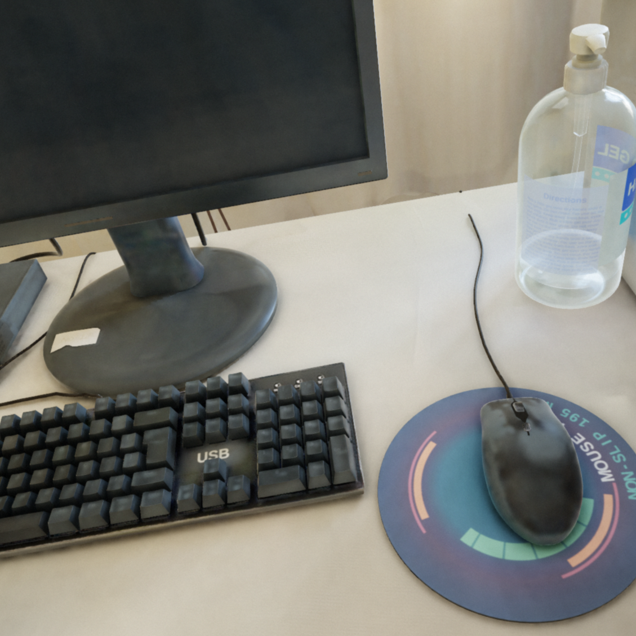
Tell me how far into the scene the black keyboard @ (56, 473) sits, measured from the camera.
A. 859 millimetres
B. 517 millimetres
B
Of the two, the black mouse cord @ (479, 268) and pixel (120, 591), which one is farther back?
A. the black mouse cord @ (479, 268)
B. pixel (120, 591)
A
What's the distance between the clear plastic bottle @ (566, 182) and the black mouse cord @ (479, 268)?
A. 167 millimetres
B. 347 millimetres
A
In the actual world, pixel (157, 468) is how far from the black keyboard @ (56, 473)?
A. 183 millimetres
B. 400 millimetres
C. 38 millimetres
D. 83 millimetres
D
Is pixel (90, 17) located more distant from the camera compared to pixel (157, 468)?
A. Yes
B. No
B
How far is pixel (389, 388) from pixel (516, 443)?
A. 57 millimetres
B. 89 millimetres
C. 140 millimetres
C
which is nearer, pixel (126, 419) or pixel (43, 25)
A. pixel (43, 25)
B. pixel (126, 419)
A
